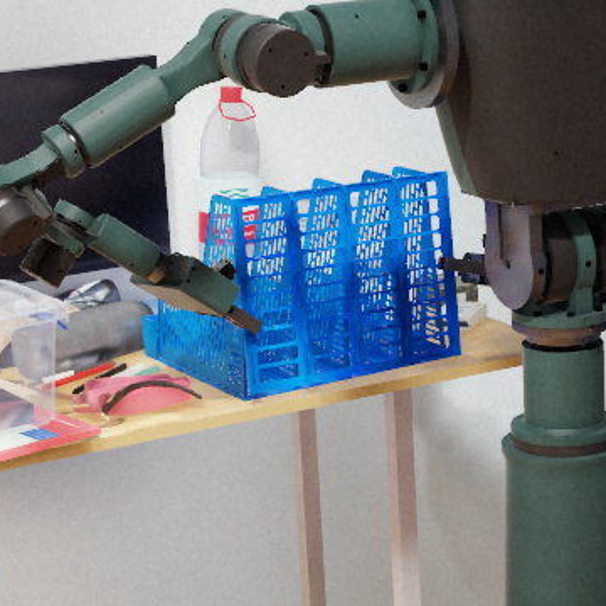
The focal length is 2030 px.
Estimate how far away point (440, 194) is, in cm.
275.5
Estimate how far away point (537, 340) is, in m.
2.460
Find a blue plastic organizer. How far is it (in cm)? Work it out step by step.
Pixel: (453, 350)
Endpoints: (334, 185), (360, 375)
Apparent span = sqrt((360 - 334)^2 + (375 - 185)^2) = 192 px
Real span ≈ 25.5 cm
Distance from the camera = focal length * real span / apparent span = 2030 * 25.5 / 192 = 269.6 cm
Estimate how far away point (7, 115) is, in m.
2.942
